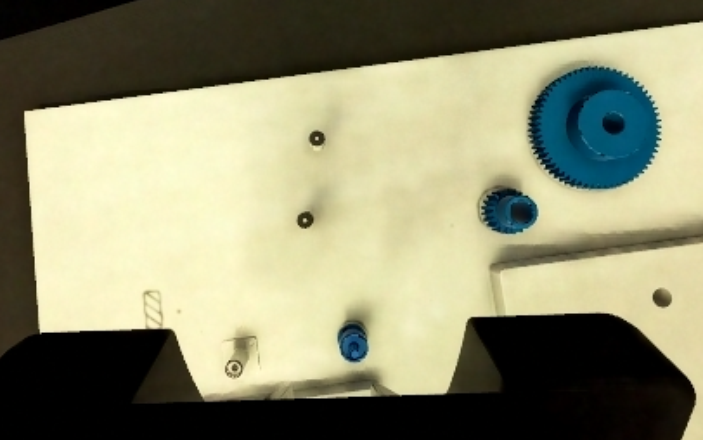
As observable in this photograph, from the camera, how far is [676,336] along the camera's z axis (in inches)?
8.30

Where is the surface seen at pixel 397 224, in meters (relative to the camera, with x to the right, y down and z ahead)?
(0.023, 0.001, 0.214)

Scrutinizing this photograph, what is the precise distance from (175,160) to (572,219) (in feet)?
0.685

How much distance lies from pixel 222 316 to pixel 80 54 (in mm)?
164

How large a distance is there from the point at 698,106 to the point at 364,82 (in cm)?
17.6

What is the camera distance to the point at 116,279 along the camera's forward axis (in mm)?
206

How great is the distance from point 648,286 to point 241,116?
0.710 ft

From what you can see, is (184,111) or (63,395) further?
(184,111)

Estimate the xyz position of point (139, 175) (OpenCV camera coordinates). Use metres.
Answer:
(-0.112, -0.024, 0.204)

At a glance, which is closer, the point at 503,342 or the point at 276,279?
the point at 503,342

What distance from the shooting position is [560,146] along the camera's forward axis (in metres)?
0.207

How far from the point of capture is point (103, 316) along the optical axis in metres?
0.207

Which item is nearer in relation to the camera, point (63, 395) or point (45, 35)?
point (63, 395)

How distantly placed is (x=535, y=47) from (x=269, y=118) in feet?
0.484

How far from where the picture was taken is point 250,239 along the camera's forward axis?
21.0cm

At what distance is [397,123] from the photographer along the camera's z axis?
0.695 ft

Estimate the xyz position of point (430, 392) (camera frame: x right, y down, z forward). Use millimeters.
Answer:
(38, 84, 219)

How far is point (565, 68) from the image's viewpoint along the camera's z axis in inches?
8.51

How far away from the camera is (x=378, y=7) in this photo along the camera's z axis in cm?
21.5

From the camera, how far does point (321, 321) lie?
0.214 m

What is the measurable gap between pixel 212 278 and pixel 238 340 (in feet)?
0.111
